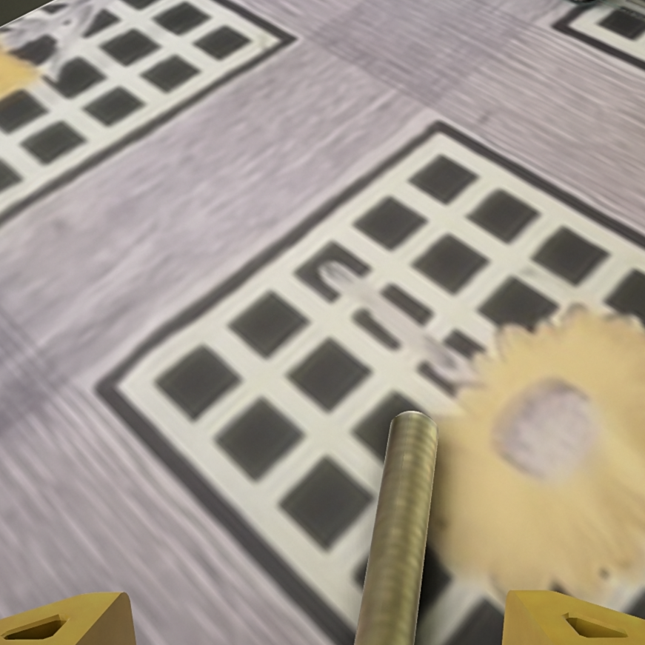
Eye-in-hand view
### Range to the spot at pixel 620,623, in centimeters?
7.7 cm

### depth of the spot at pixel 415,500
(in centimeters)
12.7 cm

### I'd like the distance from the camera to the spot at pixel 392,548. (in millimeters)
121 mm

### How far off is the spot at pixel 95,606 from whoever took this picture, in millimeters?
85 mm

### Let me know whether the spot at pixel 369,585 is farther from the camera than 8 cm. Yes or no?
yes

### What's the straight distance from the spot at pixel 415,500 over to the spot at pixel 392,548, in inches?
0.4 in

